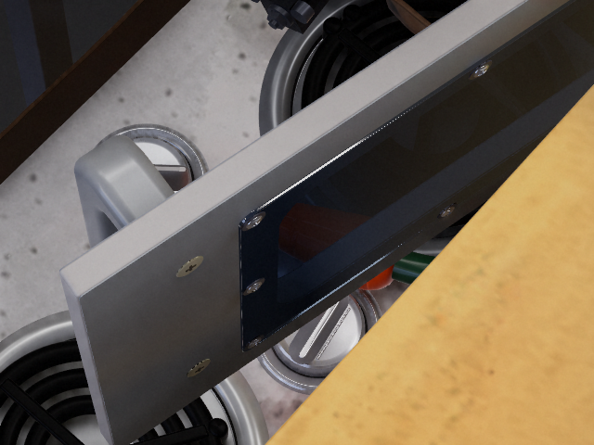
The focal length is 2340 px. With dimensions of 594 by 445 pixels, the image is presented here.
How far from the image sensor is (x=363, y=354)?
0.53 m

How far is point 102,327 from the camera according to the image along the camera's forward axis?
58.1cm

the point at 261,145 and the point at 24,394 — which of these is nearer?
the point at 261,145

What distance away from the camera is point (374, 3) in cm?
100.5

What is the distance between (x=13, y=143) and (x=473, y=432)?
469mm

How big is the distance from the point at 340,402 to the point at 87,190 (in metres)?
0.10

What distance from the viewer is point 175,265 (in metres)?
0.58

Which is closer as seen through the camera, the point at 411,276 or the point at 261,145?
the point at 261,145

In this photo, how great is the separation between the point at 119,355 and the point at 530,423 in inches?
5.10

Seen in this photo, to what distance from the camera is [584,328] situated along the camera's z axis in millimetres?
536

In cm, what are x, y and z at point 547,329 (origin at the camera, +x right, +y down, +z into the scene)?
(5.7, 2.5, 53.6)

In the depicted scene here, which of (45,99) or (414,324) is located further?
(45,99)

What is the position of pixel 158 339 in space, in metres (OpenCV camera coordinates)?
(-0.037, 0.031, 0.622)

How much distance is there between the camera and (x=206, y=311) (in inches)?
24.73

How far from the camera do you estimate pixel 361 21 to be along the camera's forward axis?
1002 mm

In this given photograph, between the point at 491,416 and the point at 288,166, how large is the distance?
0.271ft

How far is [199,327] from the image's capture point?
0.64 metres
